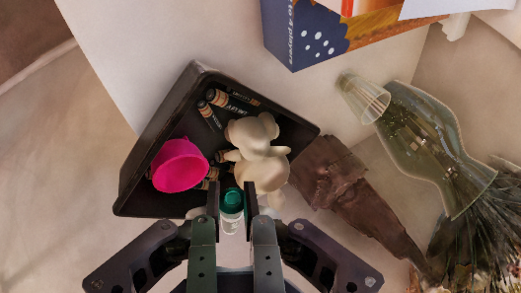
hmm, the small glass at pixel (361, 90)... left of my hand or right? It's right for the small glass at pixel (361, 90).
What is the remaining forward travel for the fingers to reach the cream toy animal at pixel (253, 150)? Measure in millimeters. 76 millimeters more.
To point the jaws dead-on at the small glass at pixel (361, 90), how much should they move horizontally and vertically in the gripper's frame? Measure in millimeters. To center the small glass at pixel (361, 90) on the tool axis, the gripper moves 152 millimeters right and 48 millimeters up.
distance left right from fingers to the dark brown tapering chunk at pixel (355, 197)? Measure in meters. Maybe 0.18 meters right.
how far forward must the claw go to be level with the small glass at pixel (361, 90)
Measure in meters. About 0.13 meters, forward only.
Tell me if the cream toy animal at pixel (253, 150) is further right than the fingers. yes
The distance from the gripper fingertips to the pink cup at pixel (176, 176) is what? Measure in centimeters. The fingertips are 12 centimeters from the pink cup at pixel (176, 176).
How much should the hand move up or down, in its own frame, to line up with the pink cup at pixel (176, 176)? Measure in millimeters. For the arm to point straight at the pink cup at pixel (176, 176), its up/down shift in gripper coordinates is 44 millimeters down.
